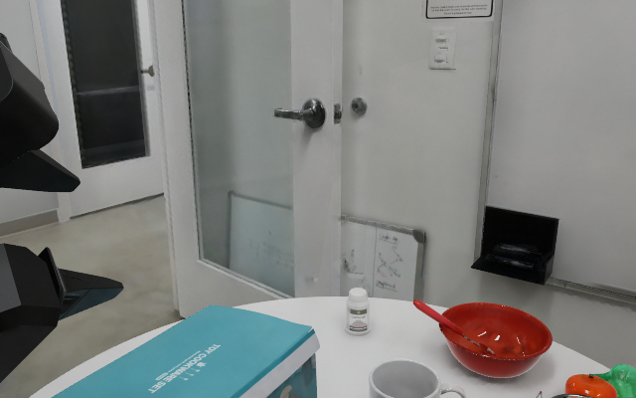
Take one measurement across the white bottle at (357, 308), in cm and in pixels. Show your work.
Actual size ~ 7.9 cm
Edges: (357, 287), (357, 336)
Size in pixels = 336 - 287 = 49 px
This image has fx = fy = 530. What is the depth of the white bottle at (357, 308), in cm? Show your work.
Depth = focal length * actual size / size in pixels = 530 * 7.9 / 49 = 85.4 cm
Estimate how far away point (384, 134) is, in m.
1.736
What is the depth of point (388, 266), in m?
1.814
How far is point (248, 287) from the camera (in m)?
2.013
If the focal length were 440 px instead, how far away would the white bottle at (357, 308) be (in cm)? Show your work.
Depth = focal length * actual size / size in pixels = 440 * 7.9 / 49 = 70.9 cm
